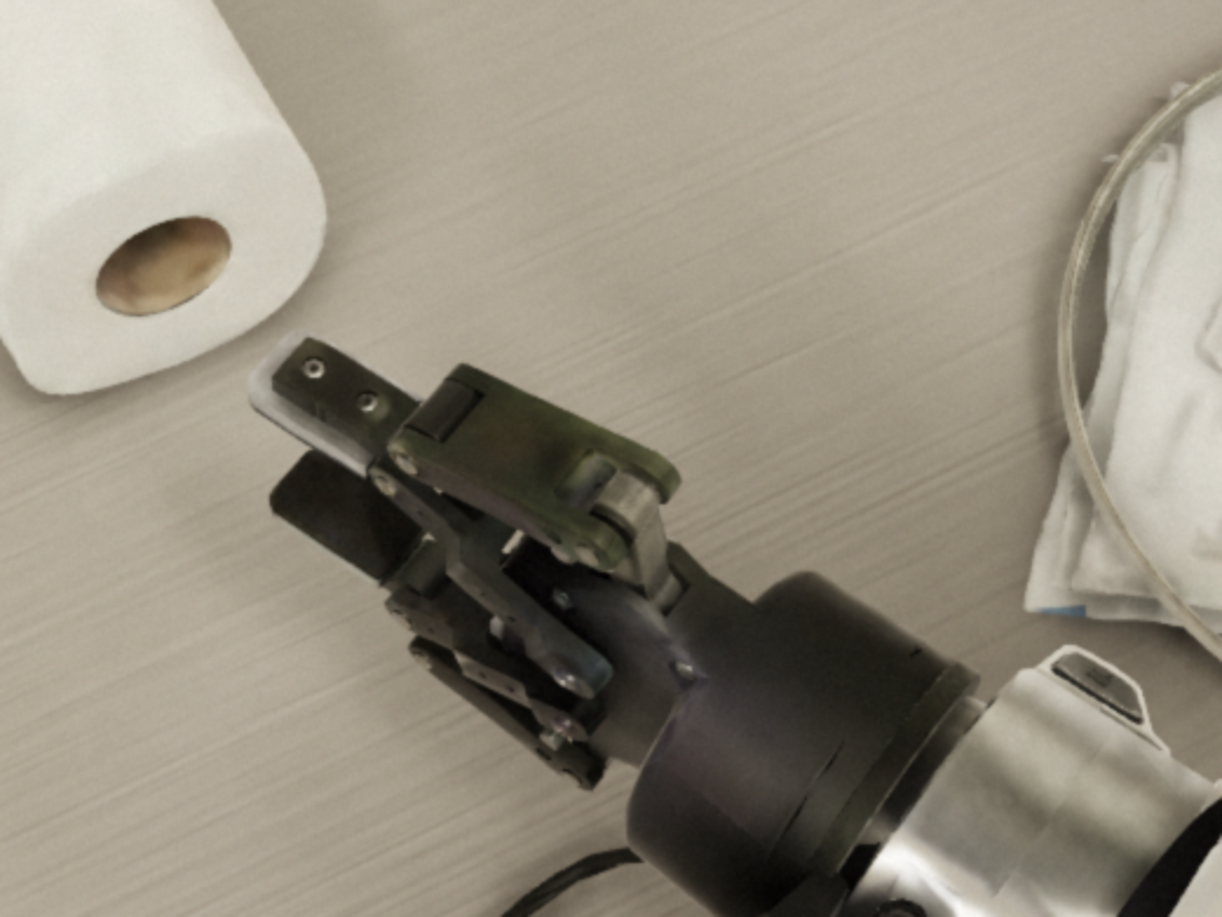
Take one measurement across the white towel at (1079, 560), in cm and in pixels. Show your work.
True span ≈ 2.9 cm
Edge pixels: (1025, 594), (1115, 539)
Apparent span = √((1115 - 1025)² + (594 - 539)²) = 105 px
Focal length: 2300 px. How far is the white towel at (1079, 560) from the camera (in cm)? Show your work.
Depth = focal length × true span / apparent span = 2300 × 2.9 / 105 = 63.5 cm
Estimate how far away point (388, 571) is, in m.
0.564
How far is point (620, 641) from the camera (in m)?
0.496
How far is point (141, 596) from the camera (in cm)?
66.7
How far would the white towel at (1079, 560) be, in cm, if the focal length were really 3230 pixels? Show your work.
Depth = focal length × true span / apparent span = 3230 × 2.9 / 105 = 89.2 cm
